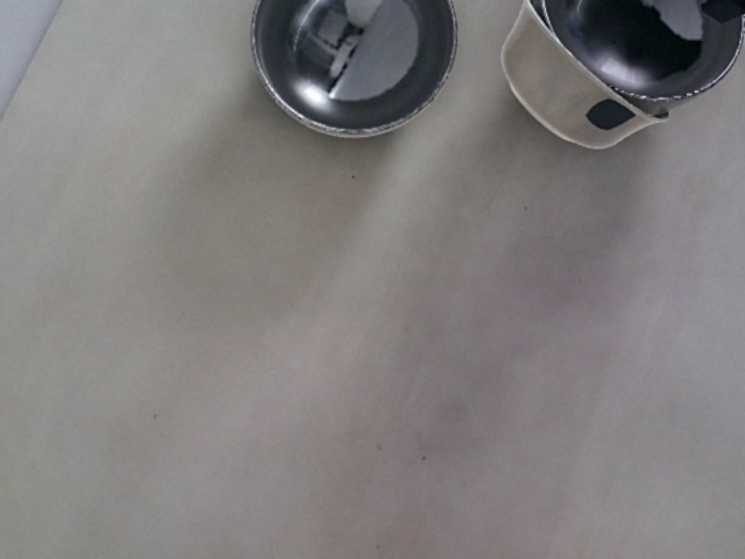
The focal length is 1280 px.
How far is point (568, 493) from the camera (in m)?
0.868
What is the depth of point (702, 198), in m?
0.899
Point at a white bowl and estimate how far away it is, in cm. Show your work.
Location: (596, 114)
Edge pixels: (511, 31), (625, 137)
Size in pixels = sqrt((625 - 511)^2 + (137 - 31)^2) = 156 px
Real size ≈ 10.1 cm
Distance = focal length * real size / size in pixels = 1280 * 10.1 / 156 = 82.9 cm
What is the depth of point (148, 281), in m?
0.896
